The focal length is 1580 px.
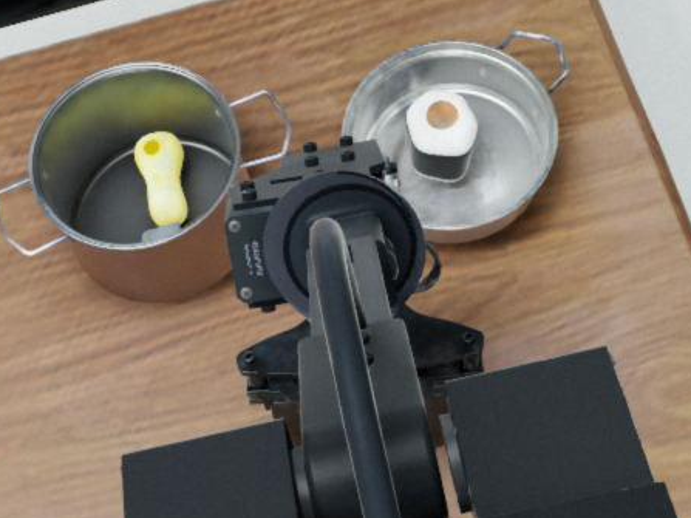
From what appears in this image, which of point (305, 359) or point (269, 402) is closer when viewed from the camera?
point (305, 359)

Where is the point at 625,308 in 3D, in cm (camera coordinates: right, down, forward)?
(12.9, 2.3, 72.6)

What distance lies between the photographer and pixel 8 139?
2.616 ft

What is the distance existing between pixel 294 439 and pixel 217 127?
0.16 metres

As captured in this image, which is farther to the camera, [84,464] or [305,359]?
[84,464]

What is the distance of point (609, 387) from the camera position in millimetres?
310

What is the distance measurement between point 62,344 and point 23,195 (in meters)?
0.08

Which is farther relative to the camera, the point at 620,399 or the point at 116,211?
the point at 116,211

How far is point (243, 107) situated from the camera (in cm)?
79.2

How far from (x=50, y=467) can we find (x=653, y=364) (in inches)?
10.97

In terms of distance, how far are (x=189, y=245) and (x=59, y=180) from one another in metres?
0.08

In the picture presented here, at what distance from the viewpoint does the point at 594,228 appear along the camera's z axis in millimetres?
745

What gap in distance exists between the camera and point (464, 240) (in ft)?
2.43

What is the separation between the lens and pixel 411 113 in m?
0.74

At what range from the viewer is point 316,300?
0.40 metres

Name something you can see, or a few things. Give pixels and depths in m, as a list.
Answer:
- yellow knife (156, 158): 0.759 m
- black white cylinder (438, 158): 0.735 m

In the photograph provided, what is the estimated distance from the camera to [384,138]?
0.78 metres

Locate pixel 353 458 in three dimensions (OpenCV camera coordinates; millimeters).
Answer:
(1, 35, 275)
